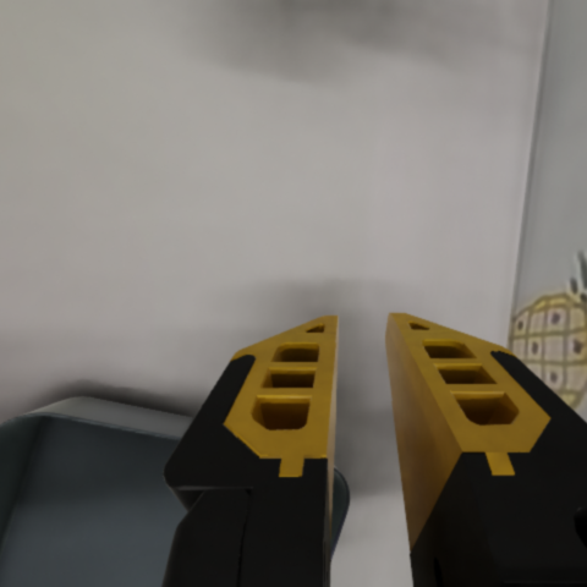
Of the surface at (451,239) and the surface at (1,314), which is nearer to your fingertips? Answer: The surface at (451,239), it's closer.
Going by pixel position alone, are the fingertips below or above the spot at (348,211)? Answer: In the image, the fingertips are below the spot at (348,211).
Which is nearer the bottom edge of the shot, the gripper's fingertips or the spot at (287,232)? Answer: The gripper's fingertips are nearer the bottom of the shot than the spot at (287,232).
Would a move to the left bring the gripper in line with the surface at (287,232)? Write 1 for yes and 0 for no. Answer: 1
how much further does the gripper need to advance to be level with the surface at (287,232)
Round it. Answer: That'd be 0.11 meters.
